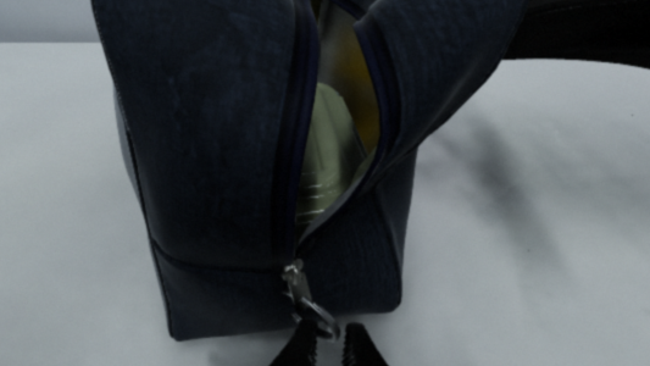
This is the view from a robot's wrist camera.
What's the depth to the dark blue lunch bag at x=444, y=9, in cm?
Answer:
around 7.3 cm
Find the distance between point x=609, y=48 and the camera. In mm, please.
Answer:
around 120 mm
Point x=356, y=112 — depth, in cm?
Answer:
around 26.3 cm
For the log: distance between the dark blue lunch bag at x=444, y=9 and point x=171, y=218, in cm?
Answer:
around 8.8 cm
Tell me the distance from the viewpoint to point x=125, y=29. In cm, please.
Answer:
around 5.9 cm
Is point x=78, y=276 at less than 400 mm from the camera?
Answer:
yes
